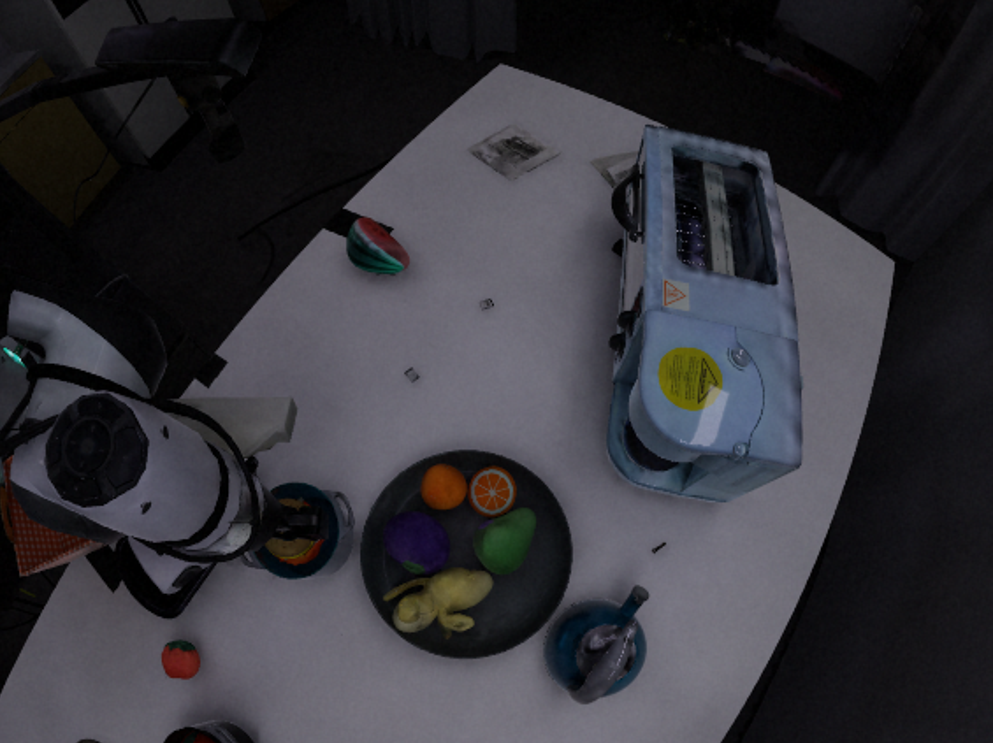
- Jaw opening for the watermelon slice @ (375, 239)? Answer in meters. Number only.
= 0.069
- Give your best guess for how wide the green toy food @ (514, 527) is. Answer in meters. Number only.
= 0.072
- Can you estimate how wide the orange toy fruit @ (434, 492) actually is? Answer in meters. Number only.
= 0.054
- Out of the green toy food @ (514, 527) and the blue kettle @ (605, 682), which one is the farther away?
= green toy food
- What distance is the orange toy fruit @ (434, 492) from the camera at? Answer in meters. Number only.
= 0.610
